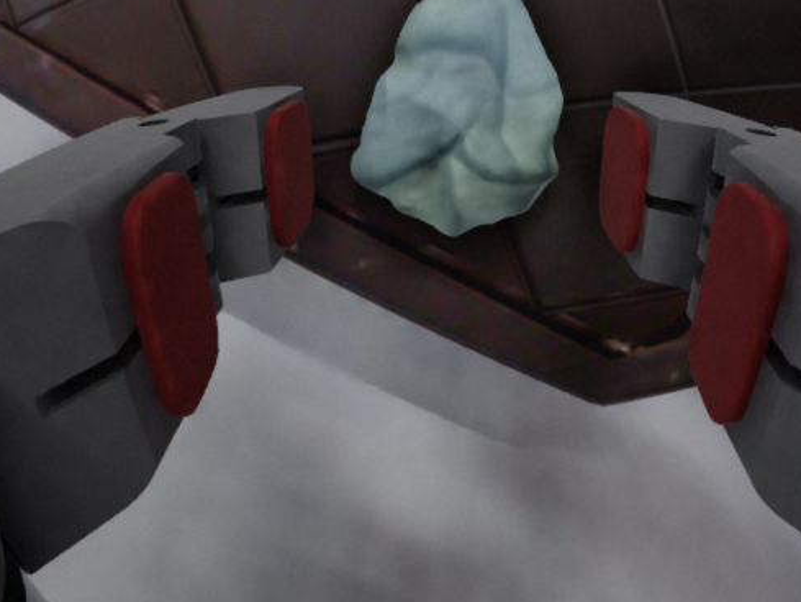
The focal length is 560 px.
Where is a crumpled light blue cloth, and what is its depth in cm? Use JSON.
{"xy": [431, 128], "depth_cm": 13.9}
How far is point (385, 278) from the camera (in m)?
0.173
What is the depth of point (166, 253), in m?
0.061
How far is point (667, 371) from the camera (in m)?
0.190
